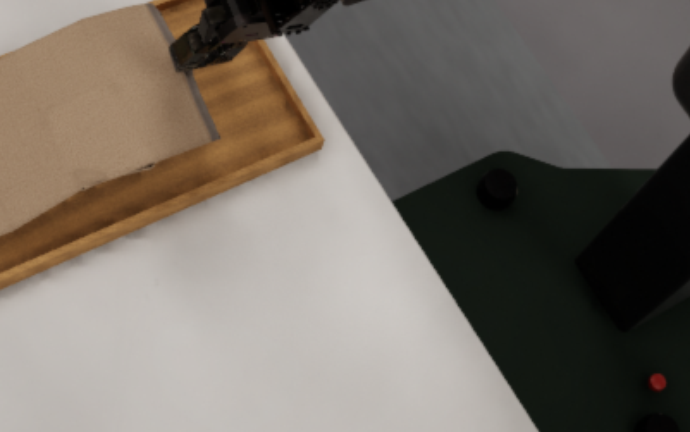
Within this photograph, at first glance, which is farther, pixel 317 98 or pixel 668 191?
pixel 668 191

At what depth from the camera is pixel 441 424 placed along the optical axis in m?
1.298

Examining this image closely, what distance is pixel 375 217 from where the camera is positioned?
1389mm

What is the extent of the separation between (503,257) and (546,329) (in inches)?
5.44

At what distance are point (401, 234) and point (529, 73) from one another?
3.813ft

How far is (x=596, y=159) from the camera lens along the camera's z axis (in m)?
2.394

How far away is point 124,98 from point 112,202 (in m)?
0.124

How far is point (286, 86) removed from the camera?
1.413m

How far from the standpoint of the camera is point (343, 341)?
1318 millimetres

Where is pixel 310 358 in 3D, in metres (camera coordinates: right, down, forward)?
(-0.038, 0.160, 1.304)

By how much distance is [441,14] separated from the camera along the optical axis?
2.475 metres

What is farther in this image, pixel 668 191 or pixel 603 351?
pixel 603 351

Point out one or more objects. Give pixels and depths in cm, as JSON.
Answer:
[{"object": "brown towel", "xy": [119, 109], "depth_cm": 128.6}]

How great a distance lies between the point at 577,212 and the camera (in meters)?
1.976

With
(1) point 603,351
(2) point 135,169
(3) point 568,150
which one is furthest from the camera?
(3) point 568,150

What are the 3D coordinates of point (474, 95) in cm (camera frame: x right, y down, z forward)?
(27.0, -25.2, 240.8)

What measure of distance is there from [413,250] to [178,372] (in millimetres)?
312

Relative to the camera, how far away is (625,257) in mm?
1790
